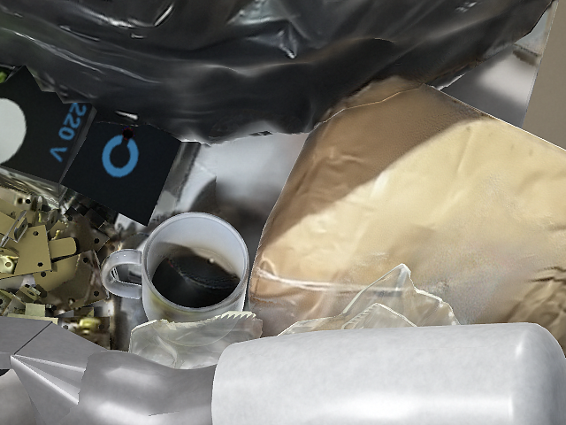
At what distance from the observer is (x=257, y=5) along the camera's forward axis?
155.5cm

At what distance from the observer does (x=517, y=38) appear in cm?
173.5

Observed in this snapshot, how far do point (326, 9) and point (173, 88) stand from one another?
0.14 meters

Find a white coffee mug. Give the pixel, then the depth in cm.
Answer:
[187,259], 169.0 cm

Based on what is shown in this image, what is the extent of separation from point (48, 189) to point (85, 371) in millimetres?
442

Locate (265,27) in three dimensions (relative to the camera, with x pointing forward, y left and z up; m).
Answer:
(1.555, 0.012, 0.133)

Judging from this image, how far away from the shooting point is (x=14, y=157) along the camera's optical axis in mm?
1652

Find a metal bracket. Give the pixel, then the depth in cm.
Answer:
[11, 256], 167.2 cm

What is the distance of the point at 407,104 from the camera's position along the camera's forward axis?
1.65 m

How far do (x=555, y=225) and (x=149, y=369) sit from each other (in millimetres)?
471

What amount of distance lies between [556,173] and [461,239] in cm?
9.9

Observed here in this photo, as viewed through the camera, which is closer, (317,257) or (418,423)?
(418,423)

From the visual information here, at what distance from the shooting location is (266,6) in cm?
155.6

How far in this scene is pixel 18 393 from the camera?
1.29 metres

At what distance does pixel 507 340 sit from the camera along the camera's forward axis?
1.16 metres

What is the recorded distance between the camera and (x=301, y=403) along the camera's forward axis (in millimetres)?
1178

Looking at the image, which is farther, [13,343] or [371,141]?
[371,141]

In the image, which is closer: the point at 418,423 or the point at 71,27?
the point at 418,423

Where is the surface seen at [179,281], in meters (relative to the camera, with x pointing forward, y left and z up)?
(1.683, 0.080, -0.053)
